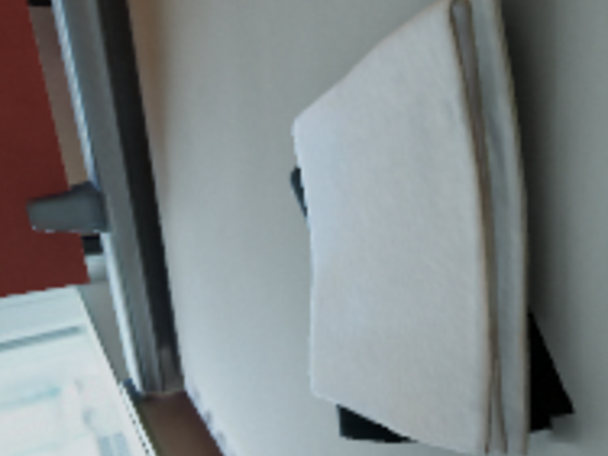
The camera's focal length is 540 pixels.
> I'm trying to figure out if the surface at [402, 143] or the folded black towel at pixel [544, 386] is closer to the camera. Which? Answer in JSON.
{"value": "folded black towel at pixel [544, 386]"}
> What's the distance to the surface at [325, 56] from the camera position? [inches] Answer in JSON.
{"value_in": 11.8}
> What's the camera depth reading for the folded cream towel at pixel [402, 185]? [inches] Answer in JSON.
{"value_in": 8.4}
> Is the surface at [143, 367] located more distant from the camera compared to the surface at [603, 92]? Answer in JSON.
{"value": true}
